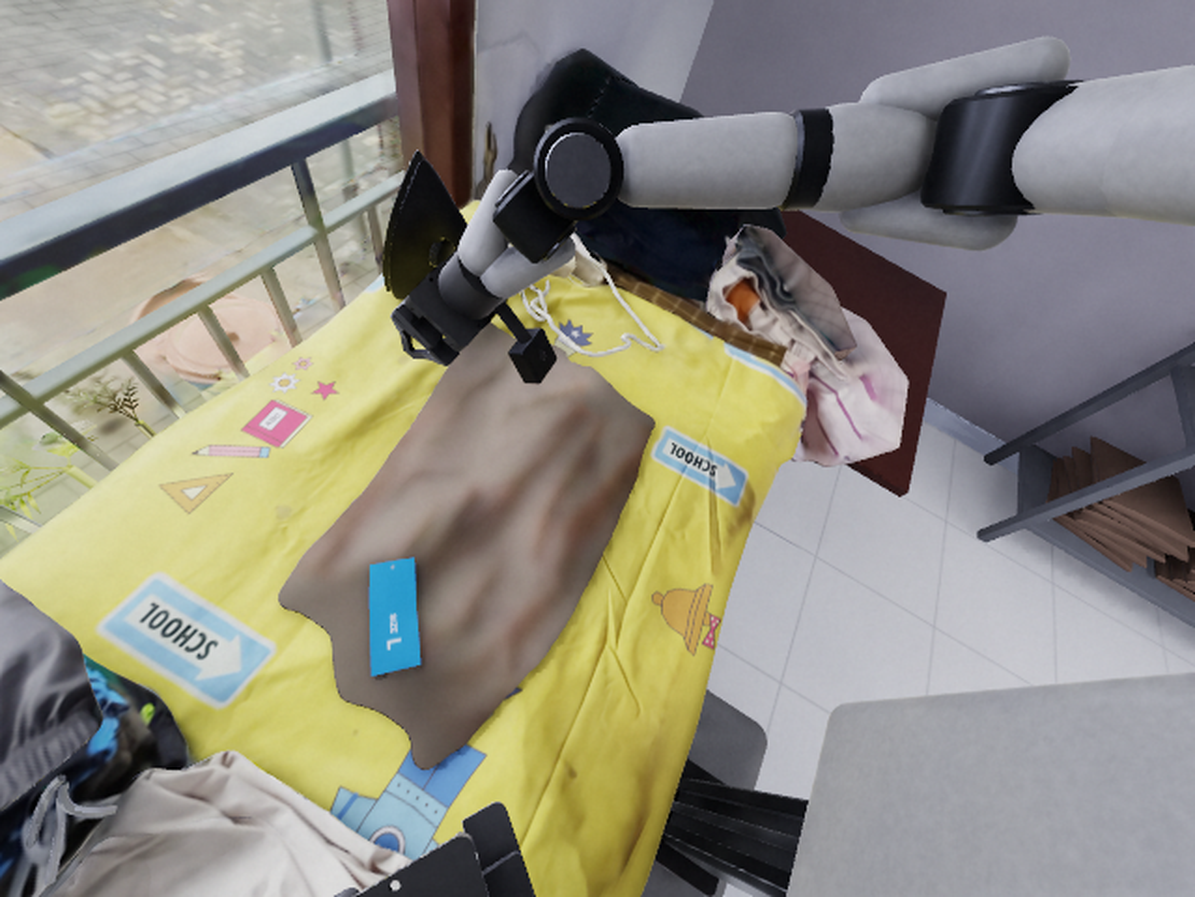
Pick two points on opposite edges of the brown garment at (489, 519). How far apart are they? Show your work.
Real size ~ 47.6 cm
Edge pixels: (349, 702), (601, 375)
Size in pixels = sqrt((601 - 349)**2 + (702 - 375)**2) = 413 px
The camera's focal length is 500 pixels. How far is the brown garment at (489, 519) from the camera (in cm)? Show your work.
Depth = focal length * real size / size in pixels = 500 * 47.6 / 413 = 57.6 cm
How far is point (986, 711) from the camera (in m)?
0.285
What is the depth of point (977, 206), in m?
0.313
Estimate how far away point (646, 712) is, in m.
0.509
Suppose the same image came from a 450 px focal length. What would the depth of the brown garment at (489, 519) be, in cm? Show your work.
Depth = focal length * real size / size in pixels = 450 * 47.6 / 413 = 51.9 cm
